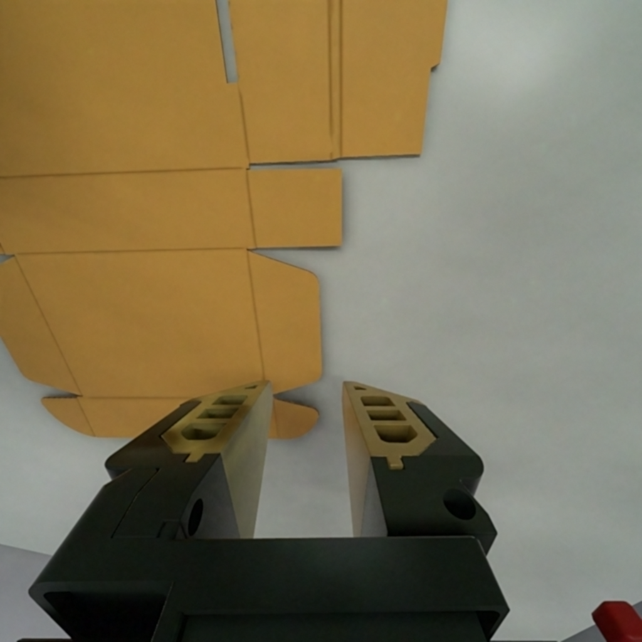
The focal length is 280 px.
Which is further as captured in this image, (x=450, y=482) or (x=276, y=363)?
(x=276, y=363)

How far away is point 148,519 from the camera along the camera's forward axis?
4.8 centimetres

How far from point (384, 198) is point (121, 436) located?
252 mm

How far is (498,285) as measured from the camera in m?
0.16

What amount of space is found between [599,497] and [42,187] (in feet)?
1.46

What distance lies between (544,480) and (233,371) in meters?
0.26

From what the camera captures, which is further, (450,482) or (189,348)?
(189,348)

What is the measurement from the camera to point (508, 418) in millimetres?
201

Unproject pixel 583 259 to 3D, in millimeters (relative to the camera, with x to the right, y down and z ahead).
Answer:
(143, -34, 151)

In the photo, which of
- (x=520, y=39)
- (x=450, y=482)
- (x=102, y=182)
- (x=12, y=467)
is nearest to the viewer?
(x=450, y=482)

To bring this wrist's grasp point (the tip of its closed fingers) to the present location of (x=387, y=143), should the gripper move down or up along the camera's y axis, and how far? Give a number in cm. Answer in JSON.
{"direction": "up", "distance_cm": 11.4}

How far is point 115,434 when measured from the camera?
0.21 metres

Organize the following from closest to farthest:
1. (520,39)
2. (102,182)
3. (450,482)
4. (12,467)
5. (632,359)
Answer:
(450,482)
(520,39)
(102,182)
(632,359)
(12,467)

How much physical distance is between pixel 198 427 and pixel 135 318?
0.408 ft

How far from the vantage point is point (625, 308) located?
0.531ft

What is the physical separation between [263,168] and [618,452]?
31.7 cm

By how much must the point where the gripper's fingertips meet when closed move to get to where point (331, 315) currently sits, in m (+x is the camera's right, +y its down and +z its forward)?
(0.012, -0.035, 0.042)

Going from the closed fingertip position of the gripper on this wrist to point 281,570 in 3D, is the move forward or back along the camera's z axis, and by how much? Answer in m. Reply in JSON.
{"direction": "back", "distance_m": 0.088}

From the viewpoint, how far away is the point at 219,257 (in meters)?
0.15

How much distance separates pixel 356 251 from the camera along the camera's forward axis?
0.505 feet

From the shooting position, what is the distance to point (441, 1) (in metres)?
0.11

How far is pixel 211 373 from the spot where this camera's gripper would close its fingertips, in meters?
0.09

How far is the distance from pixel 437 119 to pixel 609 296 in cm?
14.0

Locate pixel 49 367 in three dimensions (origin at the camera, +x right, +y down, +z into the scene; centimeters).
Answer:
(-18.7, 3.2, 19.2)

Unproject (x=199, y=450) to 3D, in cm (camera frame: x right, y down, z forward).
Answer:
(-2.9, 3.1, 6.7)

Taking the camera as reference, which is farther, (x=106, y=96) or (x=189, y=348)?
(x=189, y=348)

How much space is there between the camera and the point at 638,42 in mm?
113
